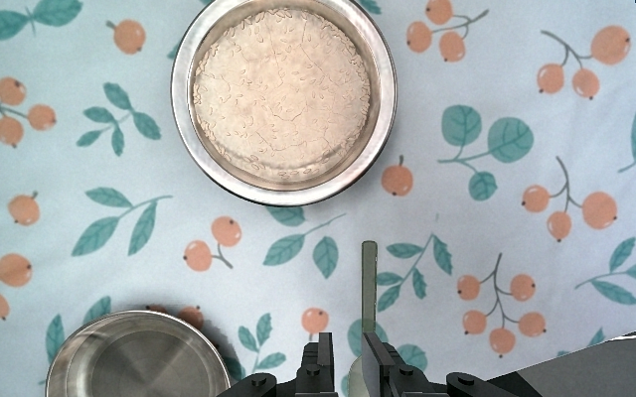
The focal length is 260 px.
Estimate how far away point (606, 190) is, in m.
0.20
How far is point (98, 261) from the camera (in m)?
0.20
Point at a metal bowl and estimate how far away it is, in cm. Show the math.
Location: (377, 113)
Edges: (170, 103), (397, 103)
Apparent size = 397 − 170 = 227 px
Physical size ≈ 13.5 cm
Depth = focal length × physical size ÷ apparent size = 260 × 13.5 ÷ 227 = 15.5 cm
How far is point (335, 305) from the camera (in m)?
0.20
